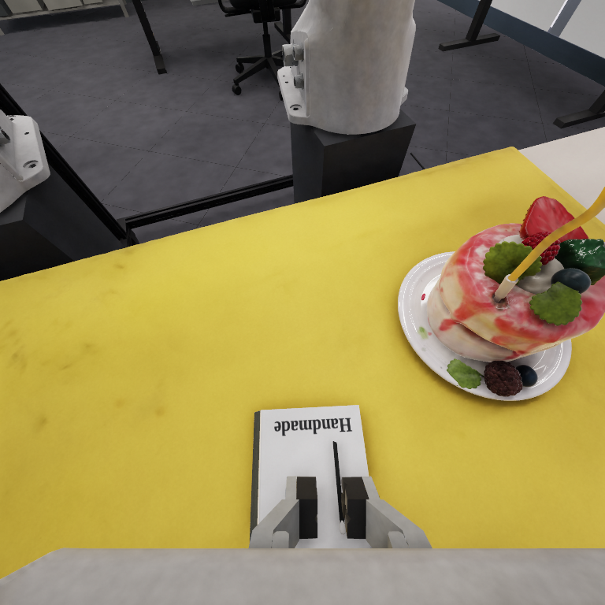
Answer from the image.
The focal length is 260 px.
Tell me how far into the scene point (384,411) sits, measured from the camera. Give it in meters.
Approximately 0.183 meters.
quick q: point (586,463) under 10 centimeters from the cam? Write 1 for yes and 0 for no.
0
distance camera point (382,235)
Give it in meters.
Close to 0.260 meters.
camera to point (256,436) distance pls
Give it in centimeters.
17.1 centimeters from the camera.
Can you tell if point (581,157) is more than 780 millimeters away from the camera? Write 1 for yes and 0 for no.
0
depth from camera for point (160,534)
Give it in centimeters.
Close to 15.3 centimeters.
